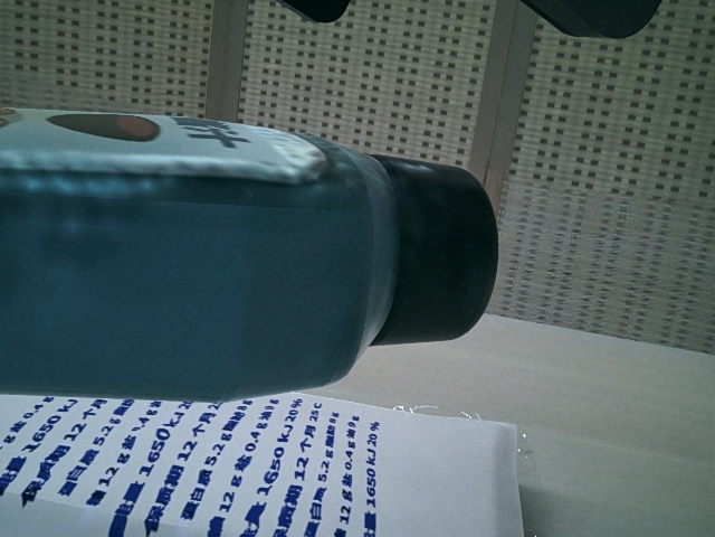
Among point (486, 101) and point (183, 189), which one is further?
point (486, 101)

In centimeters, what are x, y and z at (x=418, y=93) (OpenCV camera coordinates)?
(10.2, -29.3, 128.6)

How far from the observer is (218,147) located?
0.11 m

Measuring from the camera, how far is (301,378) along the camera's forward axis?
11.4cm

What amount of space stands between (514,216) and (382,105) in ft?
0.96

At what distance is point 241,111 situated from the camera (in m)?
1.40

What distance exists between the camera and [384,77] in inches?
51.17

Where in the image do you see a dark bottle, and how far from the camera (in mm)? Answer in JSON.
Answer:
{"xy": [292, 270], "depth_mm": 105}

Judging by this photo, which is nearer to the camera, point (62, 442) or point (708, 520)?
point (62, 442)

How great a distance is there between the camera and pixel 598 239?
4.008 feet

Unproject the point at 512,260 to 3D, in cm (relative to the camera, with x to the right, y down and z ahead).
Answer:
(25.9, -1.4, 128.5)

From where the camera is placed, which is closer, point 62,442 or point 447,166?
point 447,166

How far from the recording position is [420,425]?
0.30 m

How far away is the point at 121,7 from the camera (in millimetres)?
1250

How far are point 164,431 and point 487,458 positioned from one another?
0.391ft

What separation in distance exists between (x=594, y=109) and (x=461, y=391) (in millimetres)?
882

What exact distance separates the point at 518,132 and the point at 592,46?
0.17 m

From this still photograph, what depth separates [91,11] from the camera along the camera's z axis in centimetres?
122.5
